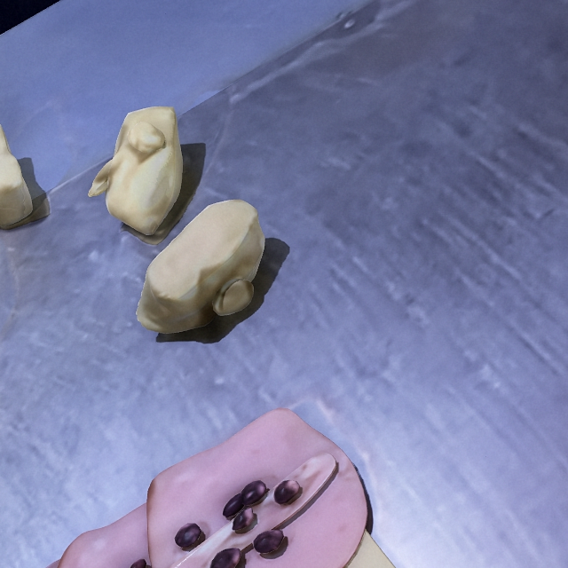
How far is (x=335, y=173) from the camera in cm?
77.1

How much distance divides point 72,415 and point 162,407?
0.067m

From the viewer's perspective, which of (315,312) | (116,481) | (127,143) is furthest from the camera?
(127,143)

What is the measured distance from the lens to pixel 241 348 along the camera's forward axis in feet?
2.220

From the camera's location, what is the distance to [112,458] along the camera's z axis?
2.130 feet

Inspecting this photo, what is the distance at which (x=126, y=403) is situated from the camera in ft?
2.228

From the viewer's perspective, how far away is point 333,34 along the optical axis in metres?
0.911

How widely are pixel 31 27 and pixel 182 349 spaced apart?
593 mm

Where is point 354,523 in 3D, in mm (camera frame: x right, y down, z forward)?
(36, 123, 546)

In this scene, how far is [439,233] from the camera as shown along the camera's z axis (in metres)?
0.686

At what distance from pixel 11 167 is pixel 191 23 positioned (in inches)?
10.17

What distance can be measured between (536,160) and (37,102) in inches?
20.53

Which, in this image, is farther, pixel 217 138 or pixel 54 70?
pixel 54 70

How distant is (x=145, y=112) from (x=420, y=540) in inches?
17.59

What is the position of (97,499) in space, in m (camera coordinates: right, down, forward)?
(-0.111, 0.128, 0.630)

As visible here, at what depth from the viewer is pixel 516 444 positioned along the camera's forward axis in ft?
1.811

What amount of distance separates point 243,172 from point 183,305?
0.557 feet

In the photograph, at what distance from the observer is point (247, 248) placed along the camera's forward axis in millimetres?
702

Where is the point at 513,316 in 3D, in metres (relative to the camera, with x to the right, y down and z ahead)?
(0.133, 0.019, 0.614)

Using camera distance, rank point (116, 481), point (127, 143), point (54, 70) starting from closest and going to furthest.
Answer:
point (116, 481)
point (127, 143)
point (54, 70)

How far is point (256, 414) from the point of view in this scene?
2.073ft

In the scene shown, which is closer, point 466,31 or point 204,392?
point 204,392

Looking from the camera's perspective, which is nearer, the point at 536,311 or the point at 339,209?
the point at 536,311
